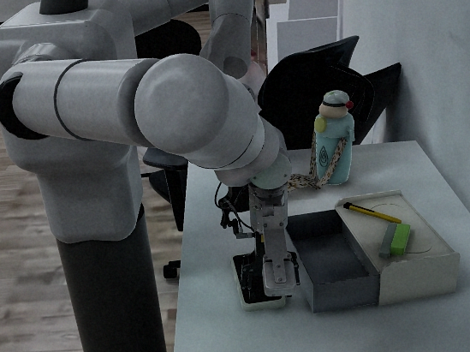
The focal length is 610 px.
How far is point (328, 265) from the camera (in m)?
1.136
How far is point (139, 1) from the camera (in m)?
1.152
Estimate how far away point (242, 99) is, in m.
0.567
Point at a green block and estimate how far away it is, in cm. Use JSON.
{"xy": [392, 243], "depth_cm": 103.2}
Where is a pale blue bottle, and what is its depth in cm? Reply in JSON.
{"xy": [337, 168], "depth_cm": 138.6}
